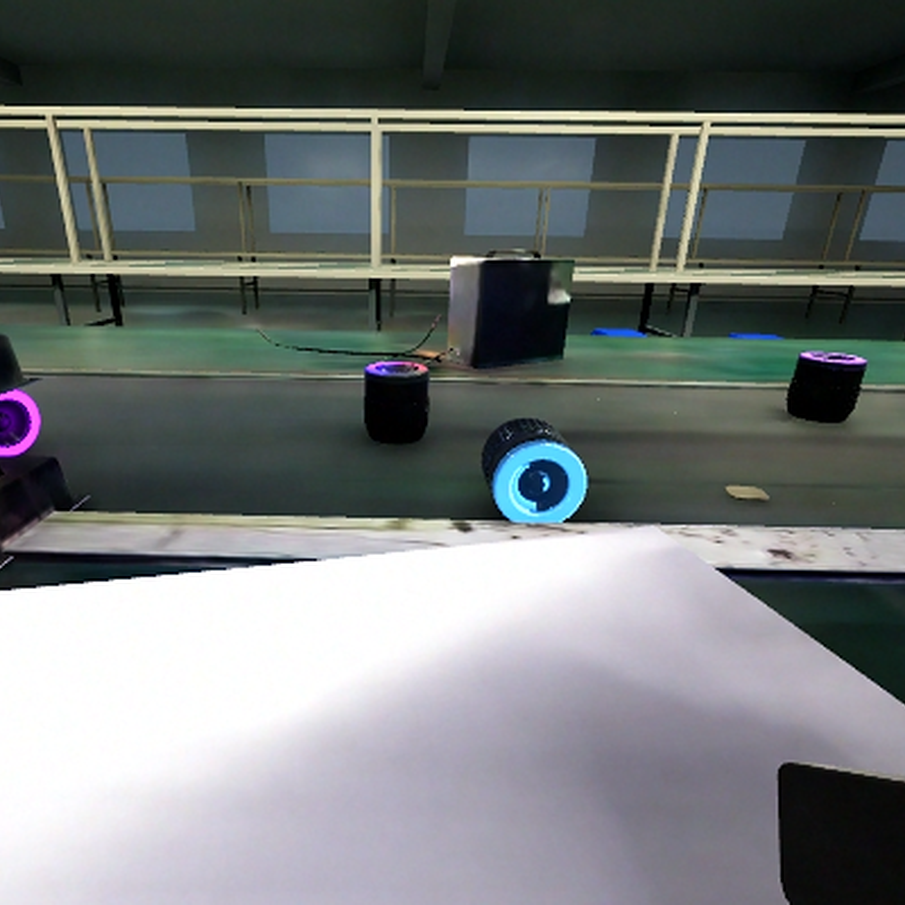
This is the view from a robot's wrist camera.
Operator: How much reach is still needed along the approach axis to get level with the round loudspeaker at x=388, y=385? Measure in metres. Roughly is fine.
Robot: 0.41 metres or so.
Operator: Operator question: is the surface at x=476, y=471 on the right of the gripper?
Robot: Yes
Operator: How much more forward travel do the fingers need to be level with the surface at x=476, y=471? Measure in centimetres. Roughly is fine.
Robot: Roughly 38 centimetres.
